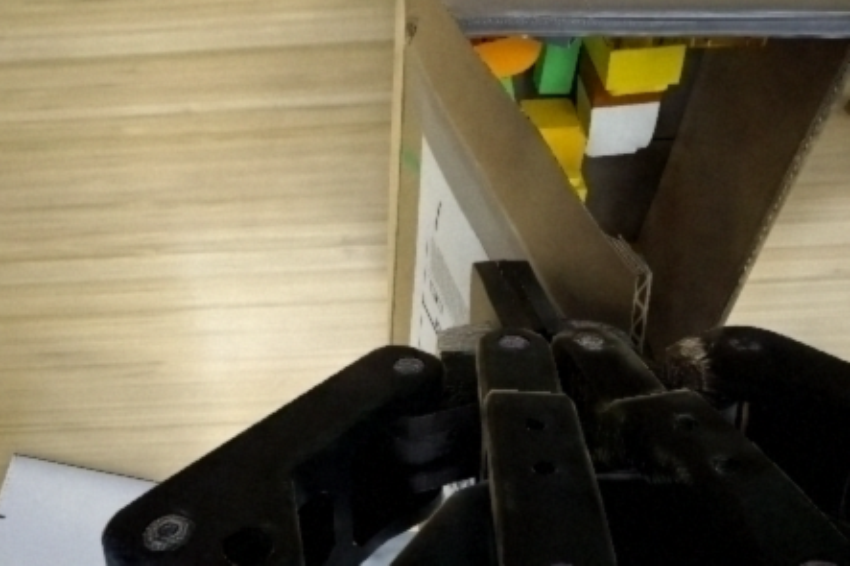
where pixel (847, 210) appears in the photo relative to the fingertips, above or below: above
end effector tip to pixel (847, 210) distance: 386 mm
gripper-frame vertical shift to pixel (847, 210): 71 mm down
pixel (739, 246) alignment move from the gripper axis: 142 mm right and 49 mm down
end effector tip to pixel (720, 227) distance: 232 mm
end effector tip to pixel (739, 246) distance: 217 mm
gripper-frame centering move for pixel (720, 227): 142 mm right and 48 mm down
